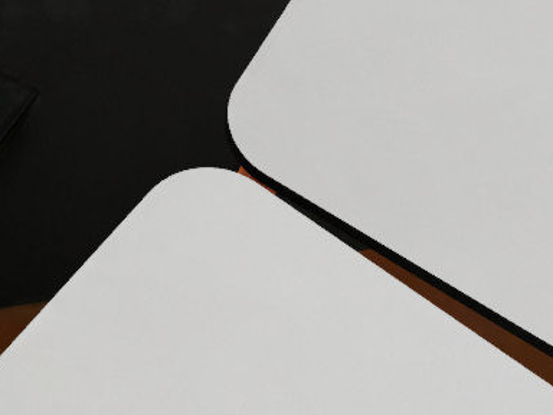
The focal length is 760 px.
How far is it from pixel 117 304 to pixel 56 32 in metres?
0.887

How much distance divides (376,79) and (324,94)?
0.109 ft

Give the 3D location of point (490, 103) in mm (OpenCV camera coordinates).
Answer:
(121, -60, 447)

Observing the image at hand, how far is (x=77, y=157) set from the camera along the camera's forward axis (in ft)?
3.480

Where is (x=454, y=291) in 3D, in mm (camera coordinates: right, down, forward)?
(89, 43, 397)

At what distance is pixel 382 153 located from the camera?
41.7 cm

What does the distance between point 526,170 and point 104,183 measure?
728 mm

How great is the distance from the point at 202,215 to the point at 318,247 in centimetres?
6.1

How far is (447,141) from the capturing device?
43.0cm

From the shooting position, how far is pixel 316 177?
40.2 centimetres

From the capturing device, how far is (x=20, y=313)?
0.954 meters

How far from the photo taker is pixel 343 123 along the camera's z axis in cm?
42.0

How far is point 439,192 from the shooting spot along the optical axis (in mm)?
415

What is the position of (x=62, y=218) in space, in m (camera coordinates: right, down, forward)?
(-0.295, 0.015, 1.020)

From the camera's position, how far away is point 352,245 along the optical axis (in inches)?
43.35

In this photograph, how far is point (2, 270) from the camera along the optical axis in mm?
972
